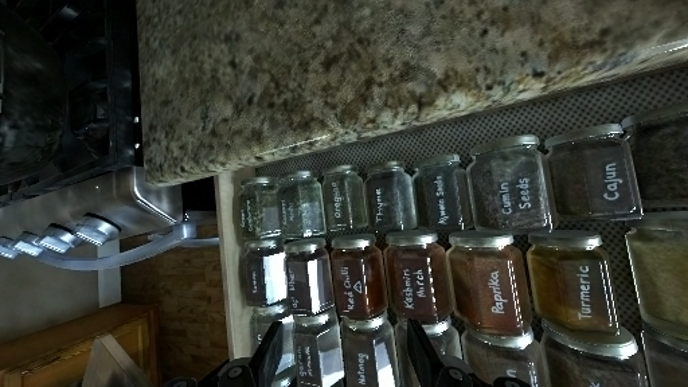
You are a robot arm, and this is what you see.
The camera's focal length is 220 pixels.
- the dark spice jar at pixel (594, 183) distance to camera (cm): 20.2
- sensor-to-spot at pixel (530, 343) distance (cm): 21.9
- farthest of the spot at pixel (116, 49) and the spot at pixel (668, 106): spot at pixel (116, 49)
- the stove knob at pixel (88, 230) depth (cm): 32.7
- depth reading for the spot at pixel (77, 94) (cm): 31.6
